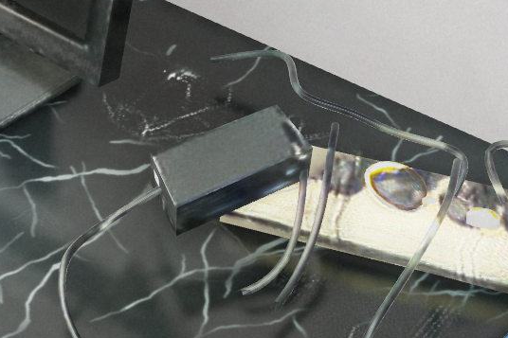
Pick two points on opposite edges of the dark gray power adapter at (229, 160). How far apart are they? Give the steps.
True size ≈ 5.7 cm
Endpoints: (215, 128), (249, 204)
Size in the image = √((249 - 215)² + (204 - 128)²) = 83 px
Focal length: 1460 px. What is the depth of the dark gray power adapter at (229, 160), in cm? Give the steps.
Depth = focal length · true size / size in the image = 1460 · 5.7 / 83 = 100.3 cm
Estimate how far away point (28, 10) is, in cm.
98.9
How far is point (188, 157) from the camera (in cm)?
98.1
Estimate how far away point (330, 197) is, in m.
0.988
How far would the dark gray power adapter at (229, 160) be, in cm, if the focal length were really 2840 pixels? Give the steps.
Depth = focal length · true size / size in the image = 2840 · 5.7 / 83 = 195.0 cm
